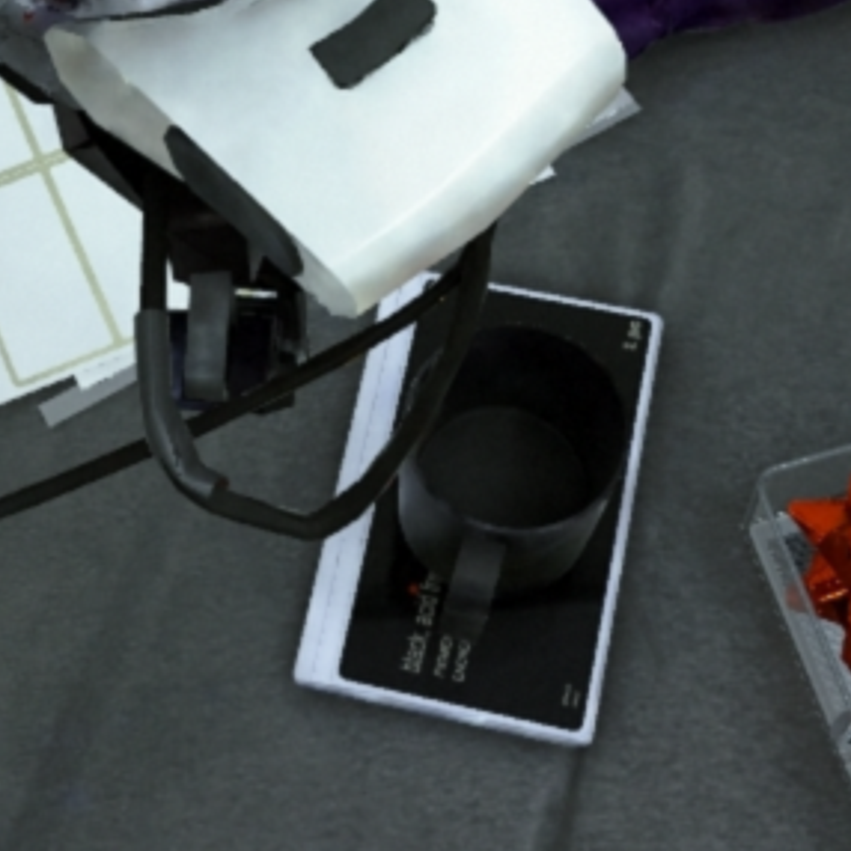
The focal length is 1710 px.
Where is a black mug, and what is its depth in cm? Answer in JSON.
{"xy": [516, 424], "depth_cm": 69.7}
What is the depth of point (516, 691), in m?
0.691
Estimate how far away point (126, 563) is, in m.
0.743
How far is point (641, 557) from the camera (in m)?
0.725
